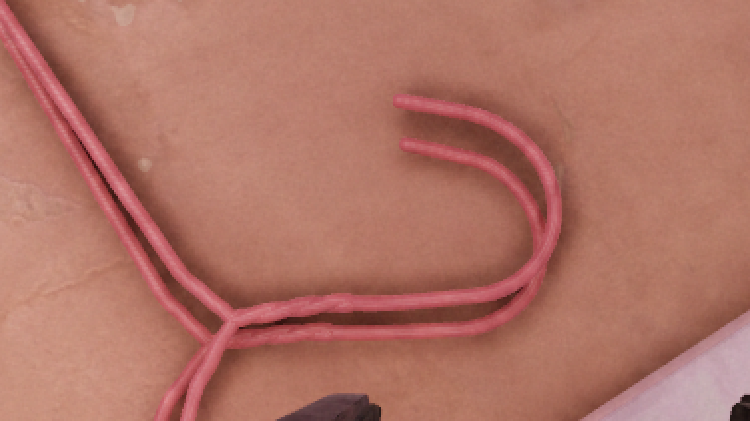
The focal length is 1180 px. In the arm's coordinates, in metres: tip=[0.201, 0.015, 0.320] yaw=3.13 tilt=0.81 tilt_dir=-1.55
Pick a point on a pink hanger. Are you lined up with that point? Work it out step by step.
Pink hanger: at (509, 130)
Where the gripper would land if lowered straight down: (524, 383)
Error right in the image ≈ -0.003 m
Error up in the image ≈ 0.072 m
Image right, in the arm's axes = (cos(yaw), sin(yaw)) = (cos(3.13), sin(3.13)) = (-1.000, 0.012)
Image up, in the arm's axes = (-sin(yaw), cos(yaw)) = (-0.012, -1.000)
Move = error right * image right + error up * image up = -0.003 * (-1.000, 0.012) + 0.072 * (-0.012, -1.000) = (0.002, -0.072) m
New position = tip + move = (0.201, 0.015) + (0.002, -0.072) = (0.203, -0.057) m
Length of the move = sqrt(0.002^2 + (-0.072)^2) = 0.072 m
Lined up (within 0.02 m)? 0.072 >= 0.02, so no
